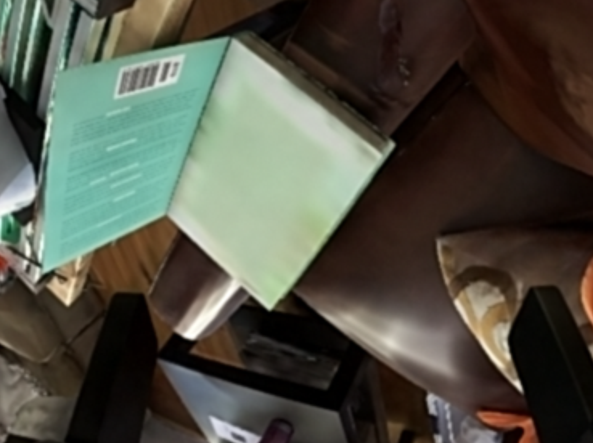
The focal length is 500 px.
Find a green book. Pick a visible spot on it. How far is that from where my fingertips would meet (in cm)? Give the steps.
Where the fingertips would meet: pixel (336, 281), depth ≈ 11.9 cm
Green book: pixel (318, 154), depth ≈ 39.4 cm
Forward = object depth - fingertip depth = 39.4 - 11.9 = 27.5 cm
Right of the fingertips ≈ 1.2 cm
Down from the fingertips ≈ -3.3 cm
Total distance = √(forward² + right² + down²) = √(27.5² + 1.2² + (-3.3)²) = 27.7 cm
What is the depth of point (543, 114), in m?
0.357
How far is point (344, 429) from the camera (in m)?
1.045
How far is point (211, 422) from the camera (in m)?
1.363
